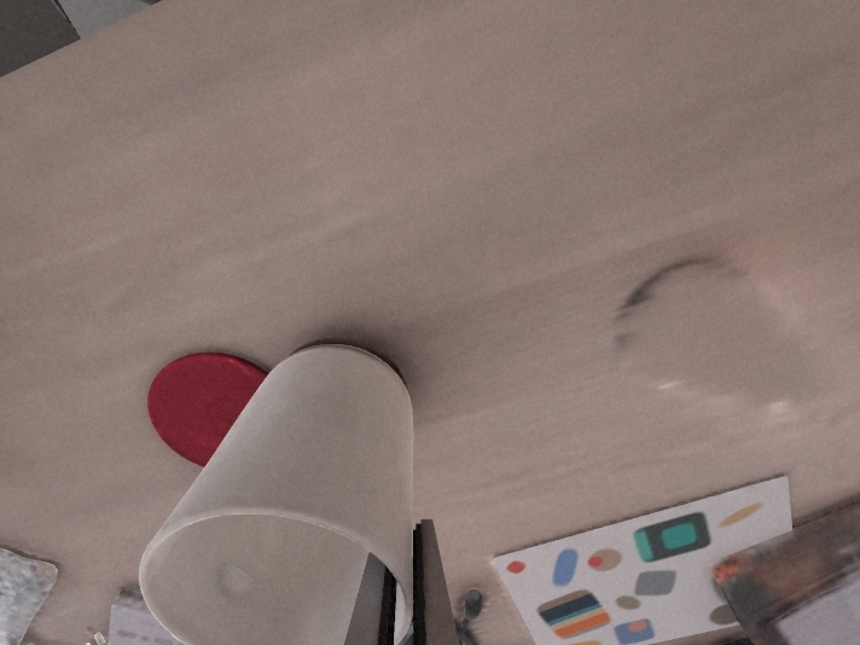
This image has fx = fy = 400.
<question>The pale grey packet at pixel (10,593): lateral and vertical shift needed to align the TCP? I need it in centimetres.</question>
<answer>30.1 cm left / 12.6 cm down</answer>
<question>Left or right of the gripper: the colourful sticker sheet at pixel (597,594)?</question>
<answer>right</answer>
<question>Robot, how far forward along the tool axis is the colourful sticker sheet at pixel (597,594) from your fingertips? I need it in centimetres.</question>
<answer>around 15.8 cm</answer>
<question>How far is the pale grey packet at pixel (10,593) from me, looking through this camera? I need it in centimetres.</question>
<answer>around 30.2 cm</answer>
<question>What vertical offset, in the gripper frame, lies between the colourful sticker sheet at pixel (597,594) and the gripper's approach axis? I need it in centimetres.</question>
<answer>12.9 cm down</answer>
